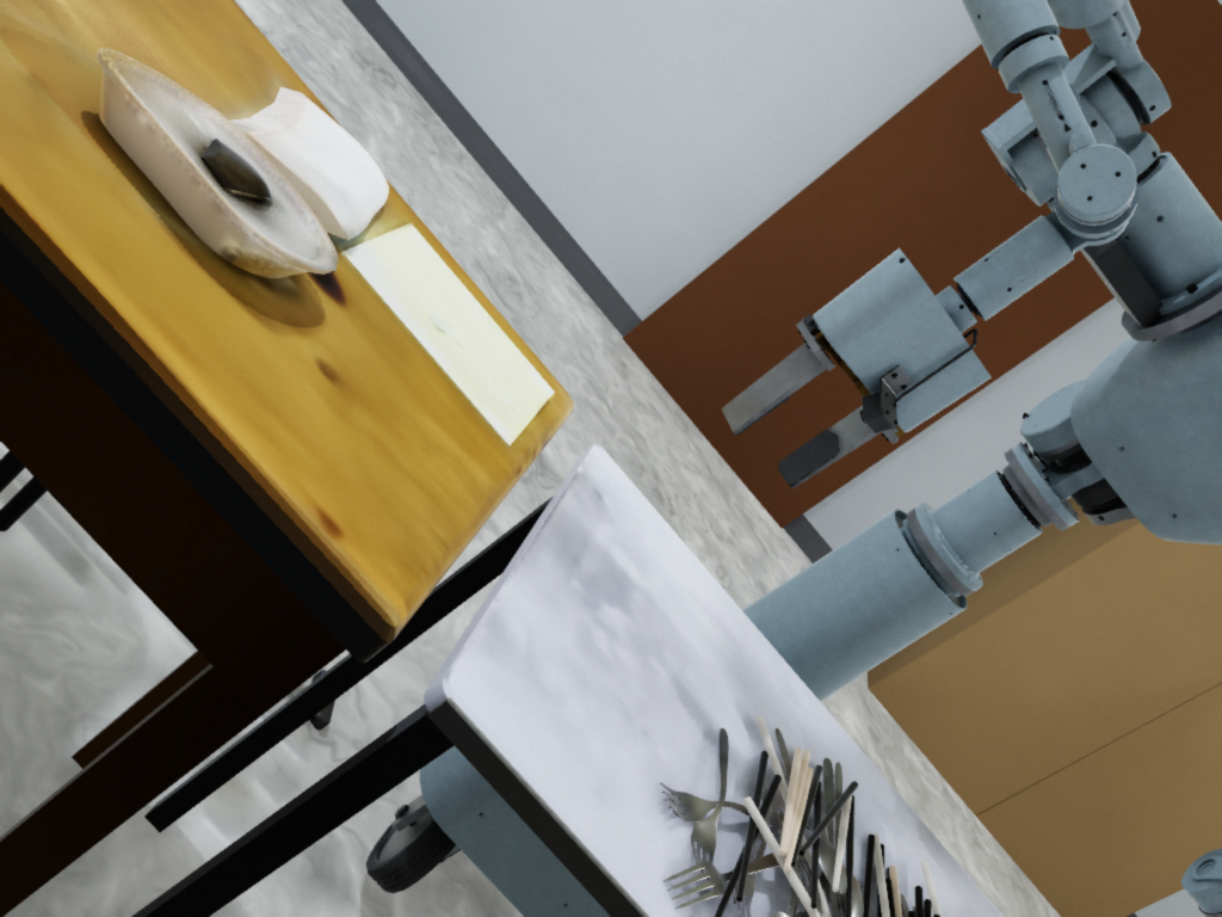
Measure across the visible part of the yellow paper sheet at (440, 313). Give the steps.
Physical size ≈ 21.3 cm
Edge pixels: (375, 237), (532, 420)
Size in the image = √((532 − 375)² + (420 − 237)²) = 241 px
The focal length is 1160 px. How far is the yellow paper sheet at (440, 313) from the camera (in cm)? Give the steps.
Distance = focal length × physical size ÷ size in the image = 1160 × 21.3 ÷ 241 = 102.5 cm
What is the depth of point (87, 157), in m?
0.758
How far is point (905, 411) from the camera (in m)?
0.950
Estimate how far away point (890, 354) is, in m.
0.899
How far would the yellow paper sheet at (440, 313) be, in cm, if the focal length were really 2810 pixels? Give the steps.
Distance = focal length × physical size ÷ size in the image = 2810 × 21.3 ÷ 241 = 248.4 cm
